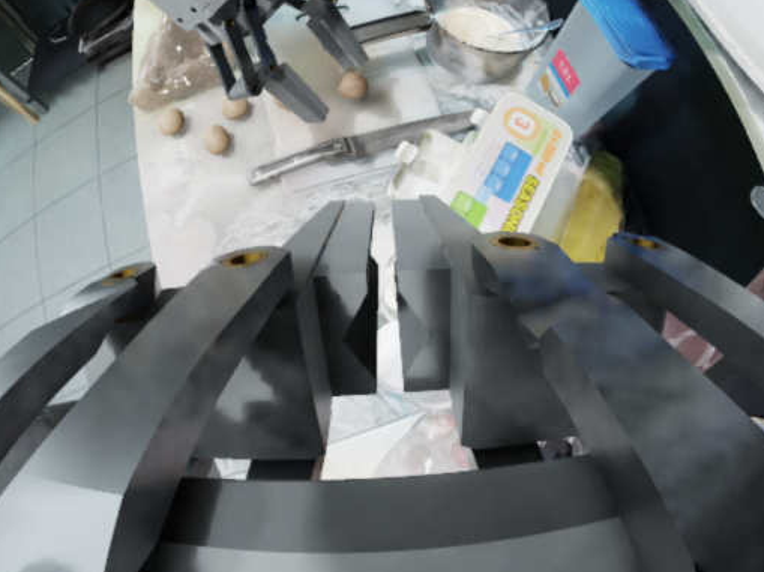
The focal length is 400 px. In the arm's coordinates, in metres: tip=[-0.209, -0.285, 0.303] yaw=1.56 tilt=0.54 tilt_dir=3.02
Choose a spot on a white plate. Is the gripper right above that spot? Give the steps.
White plate: at (724, 8)
Going straight down, the gripper lands at: (372, 318)
Error right in the picture: about 0.186 m
Error up in the picture: about 0.141 m
Picture right, in the arm's axes = (cos(yaw), sin(yaw)) = (cos(1.56), sin(1.56)) = (0.011, 1.000)
Picture up, in the arm's axes = (-sin(yaw), cos(yaw)) = (-1.000, 0.011)
Move = error right * picture right + error up * picture up = 0.186 * (0.011, 1.000) + 0.141 * (-1.000, 0.011) = (-0.139, 0.188) m
Target = tip + move = (-0.209, -0.285) + (-0.139, 0.188) = (-0.348, -0.097) m
Distance to move = sqrt((-0.139)^2 + 0.188^2) = 0.234 m
Lined up (within 0.02 m)? 0.234 >= 0.02, so no
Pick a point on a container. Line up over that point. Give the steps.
Container: at (578, 87)
Going straight down, the gripper lands at: (372, 318)
Error right in the picture: about 0.225 m
Error up in the picture: about 0.230 m
Picture right, in the arm's axes = (cos(yaw), sin(yaw)) = (cos(1.56), sin(1.56)) = (0.011, 1.000)
Picture up, in the arm's axes = (-sin(yaw), cos(yaw)) = (-1.000, 0.011)
Move = error right * picture right + error up * picture up = 0.225 * (0.011, 1.000) + 0.230 * (-1.000, 0.011) = (-0.228, 0.228) m
Target = tip + move = (-0.209, -0.285) + (-0.228, 0.228) = (-0.437, -0.057) m
Distance to move = sqrt((-0.228)^2 + 0.228^2) = 0.322 m
Lined up before moving (within 0.02 m)? 0.322 >= 0.02, so no
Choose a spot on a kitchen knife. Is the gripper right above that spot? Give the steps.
Kitchen knife: at (266, 171)
Going straight down, the gripper lands at: (372, 318)
Error right in the picture: about -0.109 m
Error up in the picture: about 0.163 m
Picture right, in the arm's axes = (cos(yaw), sin(yaw)) = (cos(1.56), sin(1.56)) = (0.011, 1.000)
Picture up, in the arm's axes = (-sin(yaw), cos(yaw)) = (-1.000, 0.011)
Move = error right * picture right + error up * picture up = -0.109 * (0.011, 1.000) + 0.163 * (-1.000, 0.011) = (-0.164, -0.107) m
Target = tip + move = (-0.209, -0.285) + (-0.164, -0.107) = (-0.373, -0.392) m
Distance to move = sqrt((-0.164)^2 + (-0.107)^2) = 0.196 m
Lined up (within 0.02 m)? 0.196 >= 0.02, so no
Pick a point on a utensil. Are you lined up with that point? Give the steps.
Utensil: at (763, 197)
Going straight down, the gripper lands at: (372, 318)
Error right in the picture: about 0.162 m
Error up in the picture: about 0.024 m
Picture right, in the arm's axes = (cos(yaw), sin(yaw)) = (cos(1.56), sin(1.56)) = (0.011, 1.000)
Picture up, in the arm's axes = (-sin(yaw), cos(yaw)) = (-1.000, 0.011)
Move = error right * picture right + error up * picture up = 0.162 * (0.011, 1.000) + 0.024 * (-1.000, 0.011) = (-0.022, 0.162) m
Target = tip + move = (-0.209, -0.285) + (-0.022, 0.162) = (-0.231, -0.123) m
Distance to move = sqrt((-0.022)^2 + 0.162^2) = 0.163 m
Lined up (within 0.02 m)? 0.163 >= 0.02, so no
